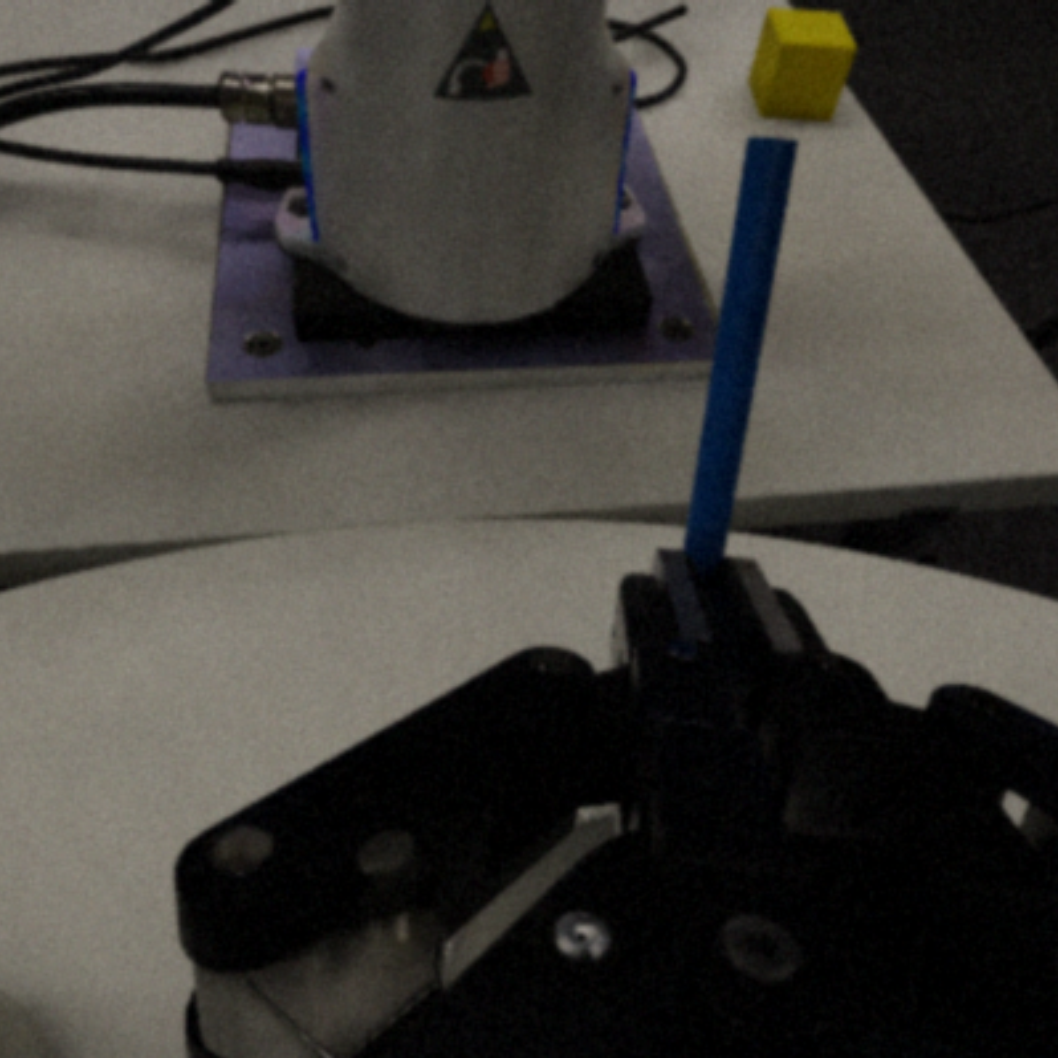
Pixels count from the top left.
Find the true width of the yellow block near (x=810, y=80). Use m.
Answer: 0.065
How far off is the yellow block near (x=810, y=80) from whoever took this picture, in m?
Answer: 0.582
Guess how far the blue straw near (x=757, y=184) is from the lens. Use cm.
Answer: 13.5
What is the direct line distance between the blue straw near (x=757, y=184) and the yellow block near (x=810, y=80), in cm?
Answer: 53.2
